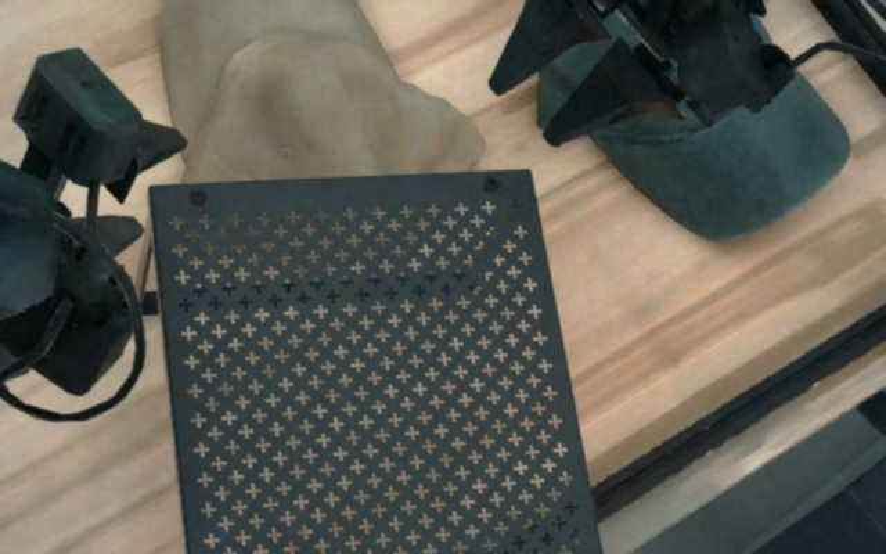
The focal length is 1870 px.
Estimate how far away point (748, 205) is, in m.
1.222
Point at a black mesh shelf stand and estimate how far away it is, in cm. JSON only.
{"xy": [193, 202], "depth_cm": 101.3}
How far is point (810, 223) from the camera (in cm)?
126.2
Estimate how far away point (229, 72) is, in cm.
115.3
